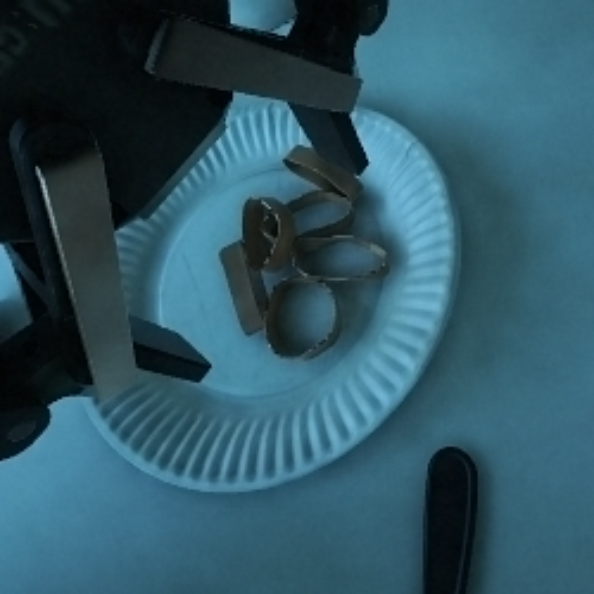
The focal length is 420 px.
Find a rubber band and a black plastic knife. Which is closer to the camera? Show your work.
Rubber band: pixel (231, 260), depth: about 22.9 cm
Black plastic knife: pixel (443, 504), depth: about 17.2 cm
Depths: 17.2 < 22.9
Closer: black plastic knife
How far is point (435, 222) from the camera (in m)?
0.207
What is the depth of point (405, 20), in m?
0.303
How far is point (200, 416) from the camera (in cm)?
21.0
